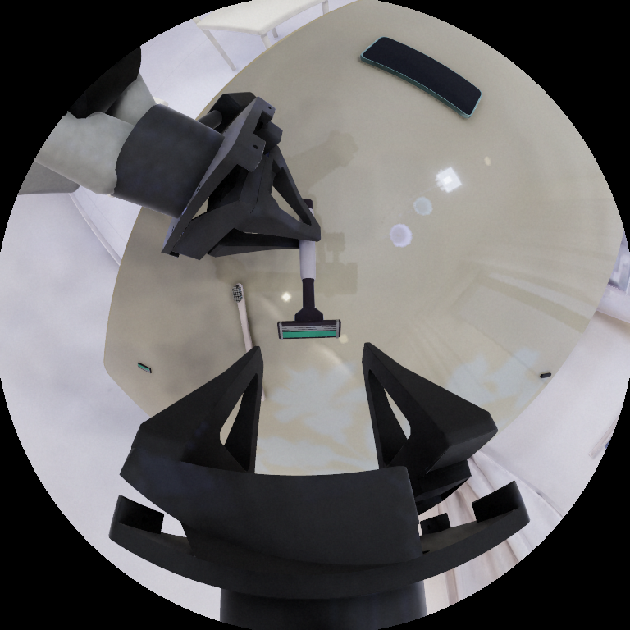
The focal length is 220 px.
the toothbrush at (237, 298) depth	253 millimeters.
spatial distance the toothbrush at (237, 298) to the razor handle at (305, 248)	130 millimeters.
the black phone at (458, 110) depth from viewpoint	153 millimeters.
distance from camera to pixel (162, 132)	57 millimeters.
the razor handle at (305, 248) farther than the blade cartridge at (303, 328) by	26 millimeters.
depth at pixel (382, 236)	230 millimeters.
